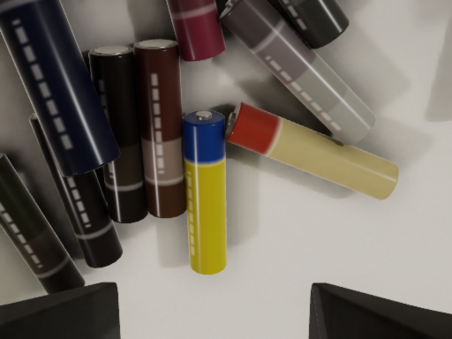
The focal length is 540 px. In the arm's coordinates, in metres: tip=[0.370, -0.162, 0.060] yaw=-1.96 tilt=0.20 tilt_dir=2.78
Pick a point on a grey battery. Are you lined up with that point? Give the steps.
Grey battery: at (342, 102)
Going straight down, the gripper lands at: (216, 193)
Error right in the picture ≈ 0.029 m
Error up in the picture ≈ 0.024 m
Picture right, in the arm's axes = (cos(yaw), sin(yaw)) = (cos(-1.96), sin(-1.96)) = (-0.379, -0.925)
Picture up, in the arm's axes = (-sin(yaw), cos(yaw)) = (0.925, -0.379)
Move = error right × picture right + error up × picture up = 0.029 × (-0.379, -0.925) + 0.024 × (0.925, -0.379) = (0.011, -0.036) m
Target = tip + move = (0.370, -0.162) + (0.011, -0.036) = (0.381, -0.198) m
Length of the move = √(0.011² + (-0.036)²) = 0.038 m
Lined up (within 0.02 m)? 0.038 ≥ 0.02, so no
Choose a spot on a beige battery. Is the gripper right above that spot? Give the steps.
Beige battery: at (376, 176)
Going straight down, the gripper lands at: (216, 193)
Error right in the picture ≈ 0.039 m
Error up in the picture ≈ 0.005 m
Picture right, in the arm's axes = (cos(yaw), sin(yaw)) = (cos(-1.96), sin(-1.96)) = (-0.379, -0.925)
Picture up, in the arm's axes = (-sin(yaw), cos(yaw)) = (0.925, -0.379)
Move = error right × picture right + error up × picture up = 0.039 × (-0.379, -0.925) + 0.005 × (0.925, -0.379) = (-0.010, -0.038) m
Target = tip + move = (0.370, -0.162) + (-0.010, -0.038) = (0.360, -0.200) m
Length of the move = √((-0.010)² + (-0.038)²) = 0.039 m
Lined up (within 0.02 m)? 0.039 ≥ 0.02, so no
